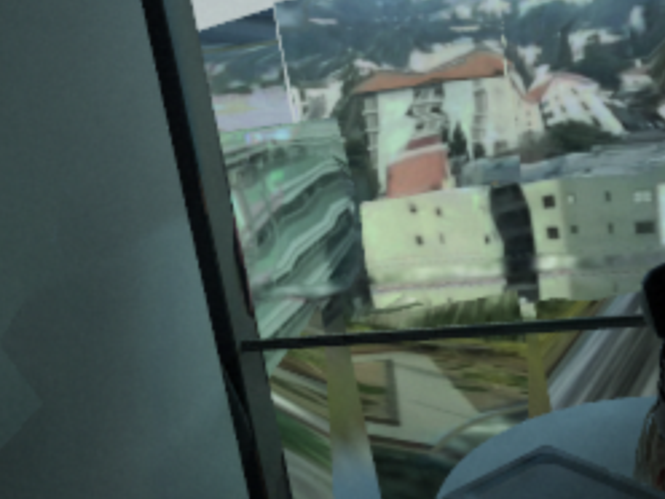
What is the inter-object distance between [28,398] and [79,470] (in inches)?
8.56

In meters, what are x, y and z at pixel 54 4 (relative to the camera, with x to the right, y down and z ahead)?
(-0.598, -0.534, 1.782)

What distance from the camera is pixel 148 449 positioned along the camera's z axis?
1.917 meters

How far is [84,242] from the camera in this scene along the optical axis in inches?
70.16

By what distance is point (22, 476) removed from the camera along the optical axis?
1.535m

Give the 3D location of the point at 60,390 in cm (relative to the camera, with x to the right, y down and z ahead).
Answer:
(-56.0, 29.7, 165.7)

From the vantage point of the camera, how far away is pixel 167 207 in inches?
83.20

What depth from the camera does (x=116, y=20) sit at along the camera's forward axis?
78.39 inches

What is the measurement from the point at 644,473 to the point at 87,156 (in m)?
1.375

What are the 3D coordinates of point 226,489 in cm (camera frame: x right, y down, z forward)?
(-30.2, 70.3, 224.3)

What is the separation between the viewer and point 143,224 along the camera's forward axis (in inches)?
78.80

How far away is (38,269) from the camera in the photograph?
1641 millimetres

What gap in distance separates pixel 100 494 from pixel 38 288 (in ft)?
1.580

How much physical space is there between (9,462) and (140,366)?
1.493 ft

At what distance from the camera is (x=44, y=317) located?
5.376 ft

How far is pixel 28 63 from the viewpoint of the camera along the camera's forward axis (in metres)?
1.682

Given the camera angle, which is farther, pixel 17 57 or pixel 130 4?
pixel 130 4

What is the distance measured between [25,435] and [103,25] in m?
0.981

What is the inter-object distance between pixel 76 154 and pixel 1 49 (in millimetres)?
266
